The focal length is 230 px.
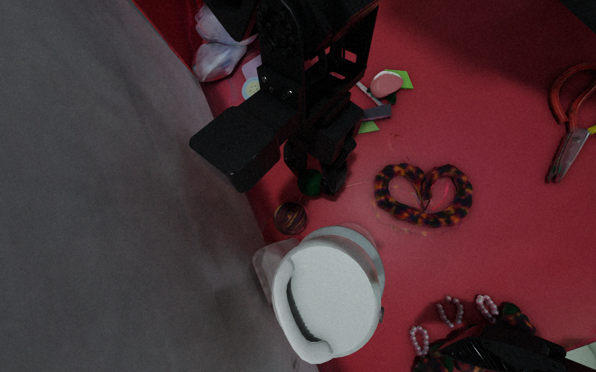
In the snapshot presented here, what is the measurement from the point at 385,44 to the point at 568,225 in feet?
1.335

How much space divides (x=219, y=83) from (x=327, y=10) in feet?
1.502

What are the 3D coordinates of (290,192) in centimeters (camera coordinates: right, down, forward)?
(-1.3, 1.2, 43.5)

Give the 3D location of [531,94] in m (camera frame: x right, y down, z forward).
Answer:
(0.369, -0.144, 0.344)

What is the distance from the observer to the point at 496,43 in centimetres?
36.8

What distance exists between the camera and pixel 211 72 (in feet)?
1.585

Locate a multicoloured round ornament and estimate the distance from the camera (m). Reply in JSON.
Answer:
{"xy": [425, 368], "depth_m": 0.313}

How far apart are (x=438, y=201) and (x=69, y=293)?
1.391 feet

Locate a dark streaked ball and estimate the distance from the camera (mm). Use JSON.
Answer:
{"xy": [289, 215], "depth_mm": 370}

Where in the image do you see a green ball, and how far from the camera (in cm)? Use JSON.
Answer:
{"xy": [308, 180], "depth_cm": 34.8}

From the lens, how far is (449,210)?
1.138ft

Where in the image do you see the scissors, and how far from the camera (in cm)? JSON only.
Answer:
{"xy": [579, 135], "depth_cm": 31.2}

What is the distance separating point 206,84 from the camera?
0.529 metres

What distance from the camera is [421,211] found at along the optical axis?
1.185ft

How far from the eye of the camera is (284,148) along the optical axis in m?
0.323

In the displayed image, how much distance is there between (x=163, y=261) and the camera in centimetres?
19.4

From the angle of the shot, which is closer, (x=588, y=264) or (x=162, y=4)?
(x=588, y=264)

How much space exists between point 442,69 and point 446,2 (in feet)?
0.429

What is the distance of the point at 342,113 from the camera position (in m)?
0.227

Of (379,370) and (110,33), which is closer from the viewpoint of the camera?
(110,33)

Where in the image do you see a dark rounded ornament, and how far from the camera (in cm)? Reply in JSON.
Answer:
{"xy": [508, 309], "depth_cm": 30.4}

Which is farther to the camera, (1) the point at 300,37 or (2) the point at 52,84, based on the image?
(2) the point at 52,84
